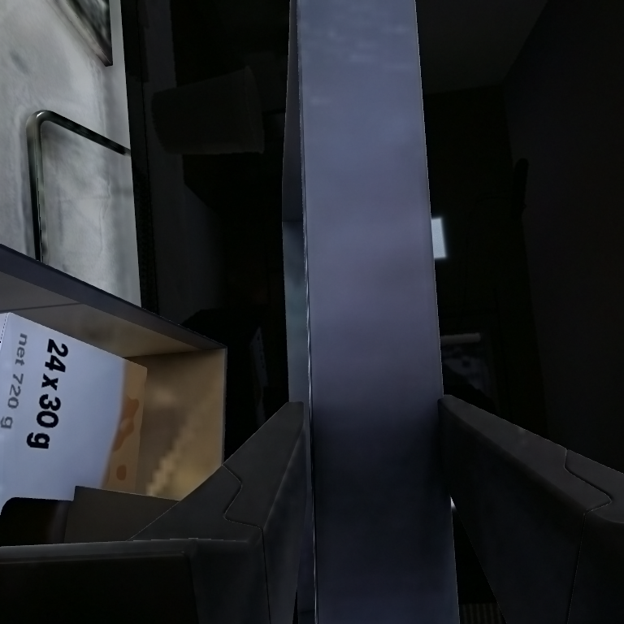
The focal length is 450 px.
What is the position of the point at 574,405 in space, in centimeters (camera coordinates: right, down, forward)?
(23.2, 8.3, 39.7)

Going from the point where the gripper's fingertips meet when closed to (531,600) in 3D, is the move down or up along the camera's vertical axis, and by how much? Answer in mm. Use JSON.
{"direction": "down", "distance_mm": 18}

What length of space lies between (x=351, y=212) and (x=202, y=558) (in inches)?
3.36

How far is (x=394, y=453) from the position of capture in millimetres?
100

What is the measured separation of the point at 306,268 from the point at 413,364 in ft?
0.11

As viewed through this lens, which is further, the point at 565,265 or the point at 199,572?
the point at 565,265

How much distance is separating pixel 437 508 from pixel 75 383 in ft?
0.68

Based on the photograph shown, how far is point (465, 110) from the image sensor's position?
16.56 inches

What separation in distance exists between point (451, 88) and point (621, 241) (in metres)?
0.21

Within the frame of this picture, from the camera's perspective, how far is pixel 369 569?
0.314 ft

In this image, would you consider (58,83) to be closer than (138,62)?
Yes

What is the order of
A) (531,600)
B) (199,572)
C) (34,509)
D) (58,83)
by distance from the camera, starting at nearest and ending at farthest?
(199,572), (531,600), (34,509), (58,83)

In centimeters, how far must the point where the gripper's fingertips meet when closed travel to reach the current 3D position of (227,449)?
35.5

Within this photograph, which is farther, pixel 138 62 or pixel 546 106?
pixel 138 62

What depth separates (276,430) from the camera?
8.6 centimetres

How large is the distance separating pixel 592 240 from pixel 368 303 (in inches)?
15.21

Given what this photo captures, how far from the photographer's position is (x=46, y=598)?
0.03m

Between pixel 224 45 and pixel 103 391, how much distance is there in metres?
0.37

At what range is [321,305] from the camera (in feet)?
0.34

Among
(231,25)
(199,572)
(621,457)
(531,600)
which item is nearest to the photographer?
(199,572)

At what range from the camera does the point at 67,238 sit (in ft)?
1.33

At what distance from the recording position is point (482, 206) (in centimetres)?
41.5

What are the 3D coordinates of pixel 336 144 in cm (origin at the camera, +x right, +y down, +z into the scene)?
(0.6, -4.1, 10.8)

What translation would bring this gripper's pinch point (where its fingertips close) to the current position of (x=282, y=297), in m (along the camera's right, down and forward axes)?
(-0.040, -0.040, 0.326)

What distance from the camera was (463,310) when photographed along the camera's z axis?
1.354 feet

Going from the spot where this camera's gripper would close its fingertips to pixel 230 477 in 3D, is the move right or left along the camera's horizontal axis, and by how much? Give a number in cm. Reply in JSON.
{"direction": "left", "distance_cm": 2.4}

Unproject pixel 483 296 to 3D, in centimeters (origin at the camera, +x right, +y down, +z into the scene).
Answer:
(15.7, -1.5, 41.1)
